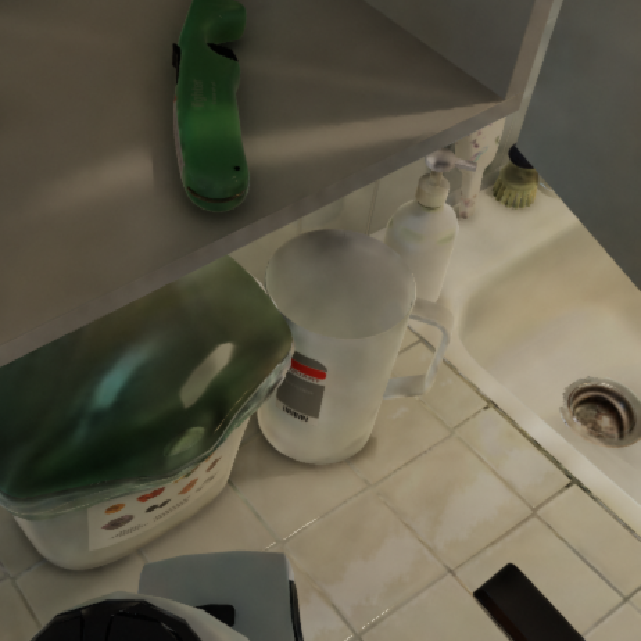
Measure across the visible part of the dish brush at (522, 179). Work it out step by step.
Actual size ≈ 4.7 cm
Endpoints: (500, 170), (536, 185)
Size in pixels = sqrt((536 - 500)^2 + (185 - 170)^2) = 39 px
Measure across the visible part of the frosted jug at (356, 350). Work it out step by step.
Actual size ≈ 22.3 cm
Endpoints: (352, 454), (362, 233)
Size in pixels = sqrt((362 - 352)^2 + (454 - 233)^2) = 221 px
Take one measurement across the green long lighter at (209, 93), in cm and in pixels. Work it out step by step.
Actual size ≈ 3.4 cm
Endpoints: (174, 94), (235, 93)
Size in pixels = sqrt((235 - 174)^2 + (94 - 93)^2) = 61 px
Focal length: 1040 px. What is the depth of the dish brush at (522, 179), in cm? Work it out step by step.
Depth = focal length * actual size / size in pixels = 1040 * 4.7 / 39 = 125.3 cm
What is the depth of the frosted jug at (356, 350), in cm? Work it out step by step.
Depth = focal length * actual size / size in pixels = 1040 * 22.3 / 221 = 104.9 cm
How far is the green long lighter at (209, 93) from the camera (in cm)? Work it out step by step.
Depth = focal length * actual size / size in pixels = 1040 * 3.4 / 61 = 58.0 cm
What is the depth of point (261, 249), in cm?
111.0
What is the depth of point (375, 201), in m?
1.188
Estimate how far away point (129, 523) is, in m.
0.893
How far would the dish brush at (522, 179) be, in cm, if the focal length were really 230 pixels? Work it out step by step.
Depth = focal length * actual size / size in pixels = 230 * 4.7 / 39 = 27.7 cm
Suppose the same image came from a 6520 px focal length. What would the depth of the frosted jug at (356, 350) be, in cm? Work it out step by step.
Depth = focal length * actual size / size in pixels = 6520 * 22.3 / 221 = 657.9 cm
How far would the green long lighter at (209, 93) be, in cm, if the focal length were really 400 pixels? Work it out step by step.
Depth = focal length * actual size / size in pixels = 400 * 3.4 / 61 = 22.3 cm
